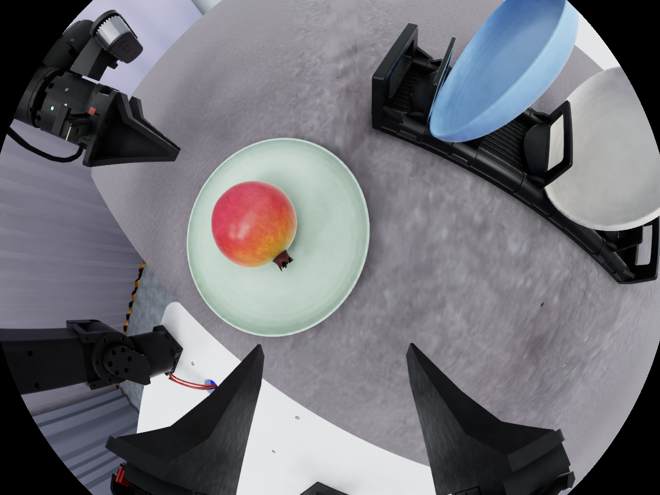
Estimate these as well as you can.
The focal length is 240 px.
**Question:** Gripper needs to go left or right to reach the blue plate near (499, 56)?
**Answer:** I'd say right.

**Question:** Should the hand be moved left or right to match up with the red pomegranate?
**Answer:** I'm going with left.

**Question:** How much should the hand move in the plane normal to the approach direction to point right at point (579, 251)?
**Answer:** You'd move 12.3 inches right and 0.5 inches up.

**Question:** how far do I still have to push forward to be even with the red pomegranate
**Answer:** Approx. 3.3 inches.

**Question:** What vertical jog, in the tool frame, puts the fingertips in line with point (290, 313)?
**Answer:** It's 2.5 inches down in the gripper's frame.

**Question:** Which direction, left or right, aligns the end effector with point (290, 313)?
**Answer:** Looks like left.

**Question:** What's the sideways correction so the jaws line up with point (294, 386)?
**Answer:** It's 1.7 inches left.

